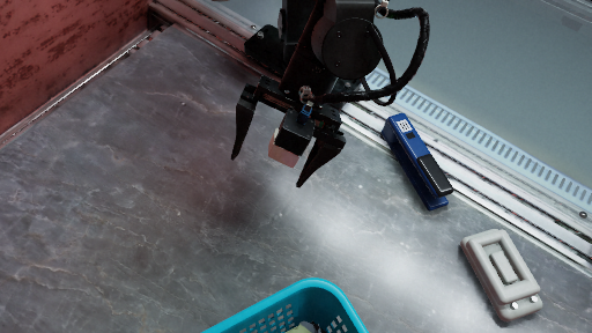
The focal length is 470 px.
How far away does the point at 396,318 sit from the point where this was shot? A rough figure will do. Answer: 23 in
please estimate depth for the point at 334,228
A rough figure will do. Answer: 26 in
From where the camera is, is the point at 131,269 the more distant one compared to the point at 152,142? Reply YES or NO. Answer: NO
